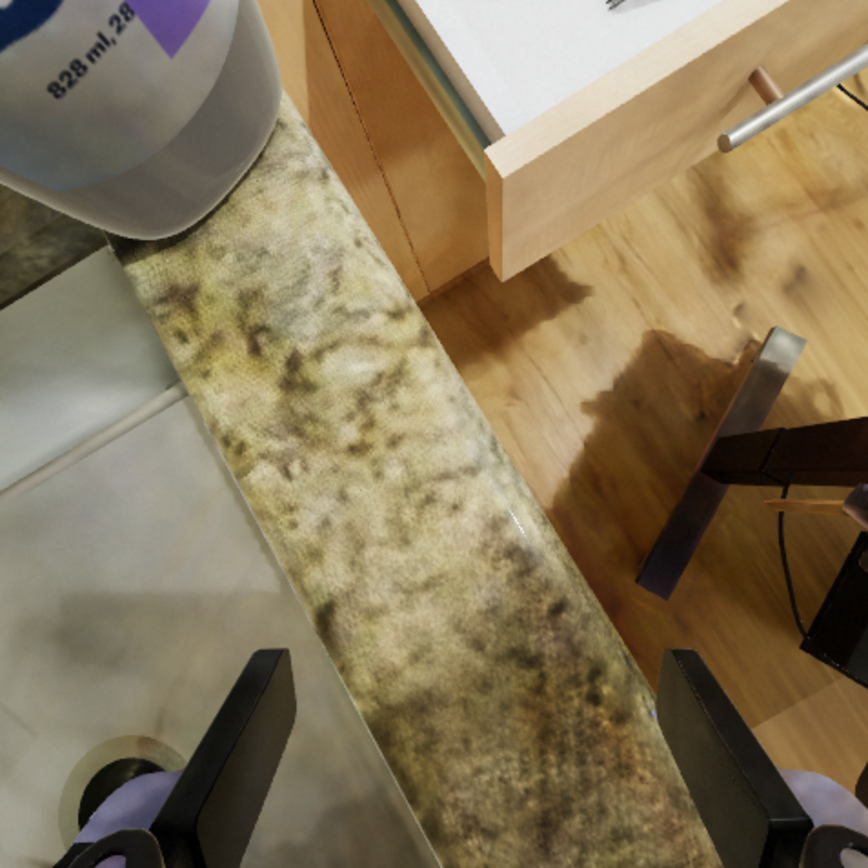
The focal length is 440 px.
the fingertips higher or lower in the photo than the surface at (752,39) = lower
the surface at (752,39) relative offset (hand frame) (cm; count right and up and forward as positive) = 14.1, 21.3, 17.3
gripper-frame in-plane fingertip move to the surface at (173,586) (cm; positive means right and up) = -22.2, -11.6
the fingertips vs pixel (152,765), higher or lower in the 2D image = higher
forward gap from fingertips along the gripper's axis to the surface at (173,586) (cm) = 18.9
